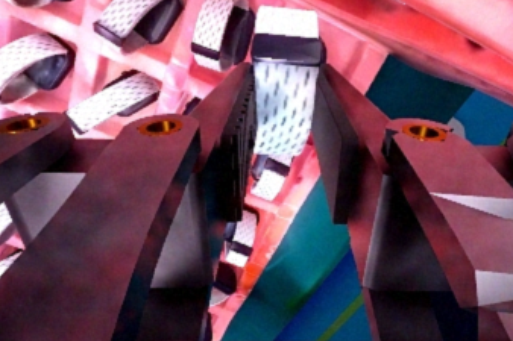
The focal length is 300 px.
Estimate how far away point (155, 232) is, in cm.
2.6
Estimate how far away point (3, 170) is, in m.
0.03
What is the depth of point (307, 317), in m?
1.52
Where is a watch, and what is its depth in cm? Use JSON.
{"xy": [278, 61], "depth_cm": 9.0}
